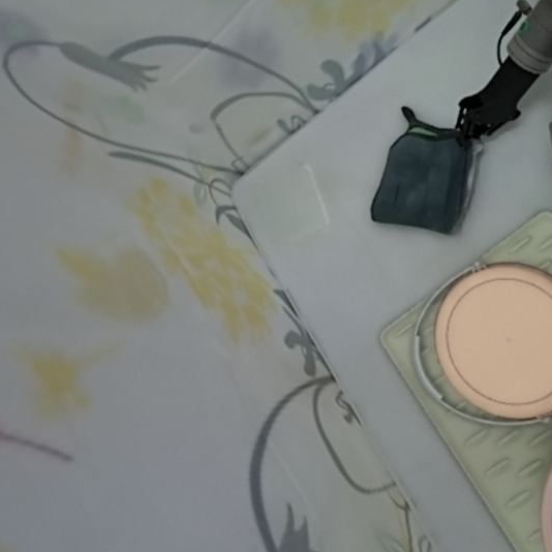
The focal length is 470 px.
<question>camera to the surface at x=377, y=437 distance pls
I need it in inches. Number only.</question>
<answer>26.6</answer>
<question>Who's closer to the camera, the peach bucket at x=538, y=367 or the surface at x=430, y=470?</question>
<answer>peach bucket at x=538, y=367</answer>
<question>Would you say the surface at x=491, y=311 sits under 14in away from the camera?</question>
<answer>no</answer>
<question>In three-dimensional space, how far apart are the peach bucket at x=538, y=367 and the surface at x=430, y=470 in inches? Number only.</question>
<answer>10.2</answer>
